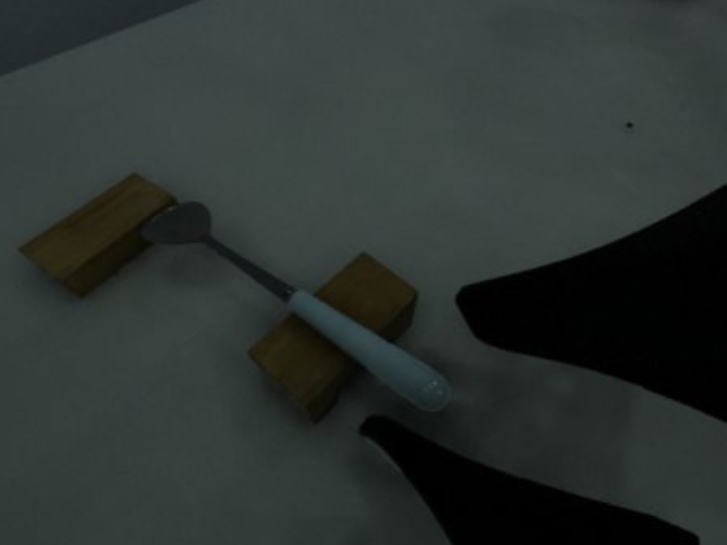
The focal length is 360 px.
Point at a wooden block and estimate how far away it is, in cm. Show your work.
Location: (109, 231)
Edge pixels: (84, 205), (125, 266)
Size in the image = sqrt((125 - 84)^2 + (266 - 205)^2) = 73 px
Real size ≈ 3.4 cm
Depth = focal length * real size / size in the image = 360 * 3.4 / 73 = 16.8 cm
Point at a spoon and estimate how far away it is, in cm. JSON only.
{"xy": [350, 339], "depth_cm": 11.6}
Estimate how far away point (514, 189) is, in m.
0.21
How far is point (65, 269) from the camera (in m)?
0.15
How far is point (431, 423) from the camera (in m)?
0.14
